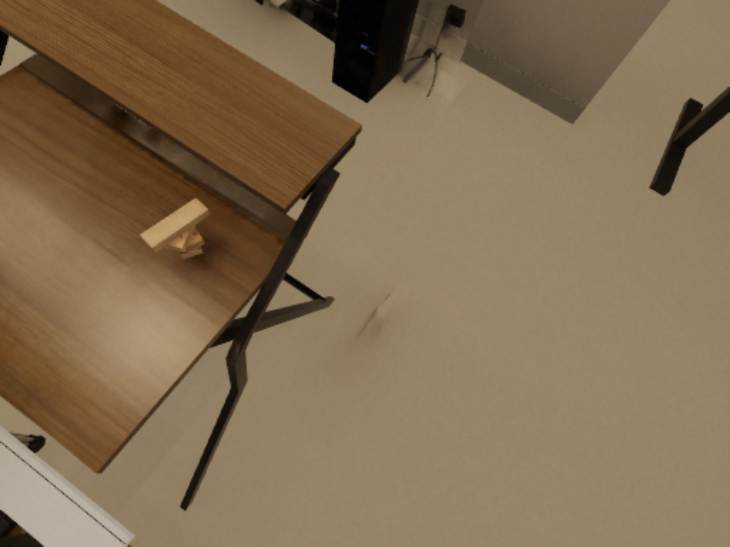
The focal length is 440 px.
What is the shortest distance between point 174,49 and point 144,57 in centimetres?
4.8

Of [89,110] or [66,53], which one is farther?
[89,110]

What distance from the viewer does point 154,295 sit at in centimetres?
67.0

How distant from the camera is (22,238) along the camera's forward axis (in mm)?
679

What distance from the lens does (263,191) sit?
0.618m

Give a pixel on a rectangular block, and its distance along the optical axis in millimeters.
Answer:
(158,230), 620 millimeters

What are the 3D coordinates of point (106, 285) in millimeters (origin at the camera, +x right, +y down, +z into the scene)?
(-394, 18, 666)

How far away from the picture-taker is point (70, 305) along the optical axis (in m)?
0.647

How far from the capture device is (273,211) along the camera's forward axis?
0.759m

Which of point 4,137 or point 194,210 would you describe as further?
point 4,137

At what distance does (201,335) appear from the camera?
0.655m

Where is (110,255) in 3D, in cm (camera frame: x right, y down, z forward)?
(-40.0, -2.8, 68.7)

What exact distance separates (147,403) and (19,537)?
43.6 centimetres

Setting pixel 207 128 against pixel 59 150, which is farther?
pixel 59 150

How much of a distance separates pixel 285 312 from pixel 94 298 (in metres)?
0.399

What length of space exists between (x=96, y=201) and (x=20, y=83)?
30.4 cm

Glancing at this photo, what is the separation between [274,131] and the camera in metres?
0.664

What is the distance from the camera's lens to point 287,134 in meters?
0.666
